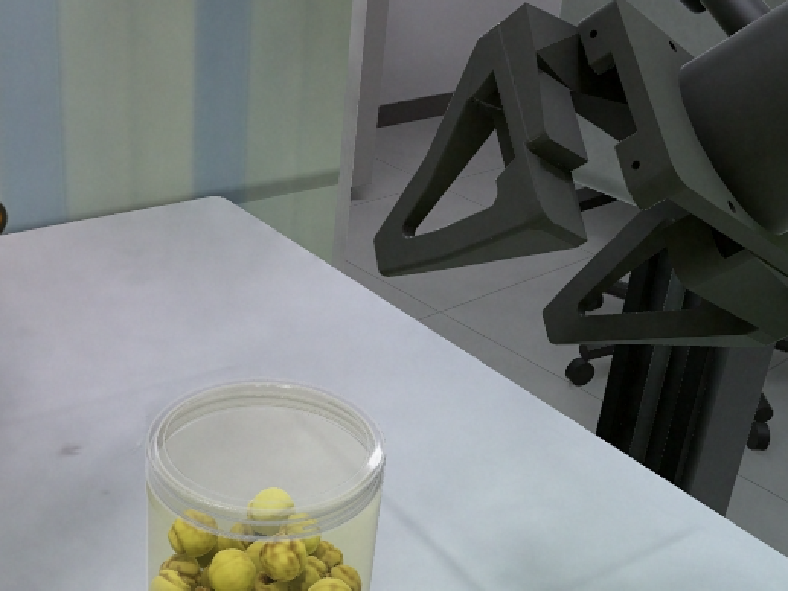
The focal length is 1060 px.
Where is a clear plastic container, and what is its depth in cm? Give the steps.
Pixel: (311, 437)
Edges: (146, 459), (385, 459)
Span in pixels = 385 - 146 = 239 px
Physical span ≈ 9.5 cm
Depth = focal length × physical span / span in pixels = 1060 × 9.5 / 239 = 42.1 cm
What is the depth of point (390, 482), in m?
0.620
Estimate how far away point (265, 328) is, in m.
0.775
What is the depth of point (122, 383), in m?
0.692
